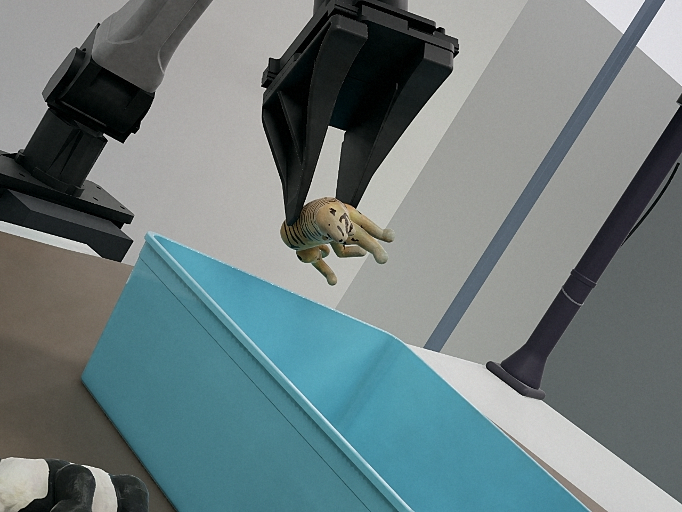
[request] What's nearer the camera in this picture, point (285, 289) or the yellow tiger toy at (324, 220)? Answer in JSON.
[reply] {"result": "yellow tiger toy at (324, 220)"}
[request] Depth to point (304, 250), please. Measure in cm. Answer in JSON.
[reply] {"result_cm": 84.2}
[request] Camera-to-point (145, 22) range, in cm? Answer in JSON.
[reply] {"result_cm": 122.5}
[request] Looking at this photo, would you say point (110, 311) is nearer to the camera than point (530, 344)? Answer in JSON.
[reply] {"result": true}
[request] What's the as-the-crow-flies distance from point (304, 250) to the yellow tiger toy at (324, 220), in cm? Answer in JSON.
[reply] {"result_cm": 7.1}
